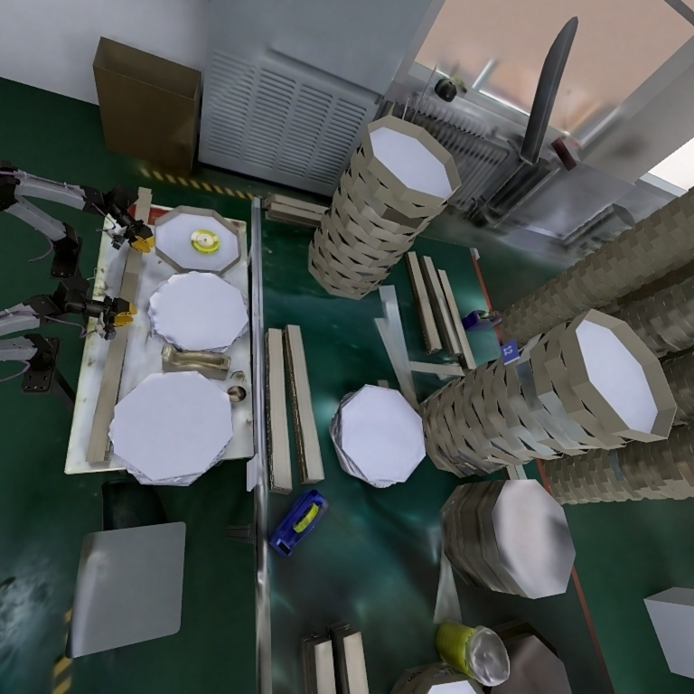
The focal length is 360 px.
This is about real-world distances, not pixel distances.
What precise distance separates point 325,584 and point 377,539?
23.4 cm

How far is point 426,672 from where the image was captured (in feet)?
3.720

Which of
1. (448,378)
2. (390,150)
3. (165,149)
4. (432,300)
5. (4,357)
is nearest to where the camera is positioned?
(4,357)

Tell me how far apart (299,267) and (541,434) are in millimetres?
1191

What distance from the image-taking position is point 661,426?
3.311 feet

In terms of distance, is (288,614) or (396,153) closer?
(288,614)

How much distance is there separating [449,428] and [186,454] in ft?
3.122

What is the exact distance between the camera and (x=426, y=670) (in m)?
1.141

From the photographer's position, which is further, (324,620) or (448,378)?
(448,378)

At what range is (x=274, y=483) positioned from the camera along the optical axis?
3.902ft

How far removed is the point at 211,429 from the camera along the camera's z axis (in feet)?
4.159

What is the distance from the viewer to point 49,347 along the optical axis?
45.76 inches

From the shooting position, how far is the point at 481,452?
51.66 inches

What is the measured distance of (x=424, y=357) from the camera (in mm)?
1771

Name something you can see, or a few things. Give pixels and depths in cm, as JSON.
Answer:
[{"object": "offcuts", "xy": [398, 345], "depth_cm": 173.2}, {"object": "tape dispenser", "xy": [178, 363], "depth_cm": 136.3}]

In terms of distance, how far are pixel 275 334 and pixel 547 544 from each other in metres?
1.243

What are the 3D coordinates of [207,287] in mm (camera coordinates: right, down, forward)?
(-599, -254, 1546)

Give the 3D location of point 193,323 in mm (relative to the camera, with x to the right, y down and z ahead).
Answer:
(-619, -97, 1456)
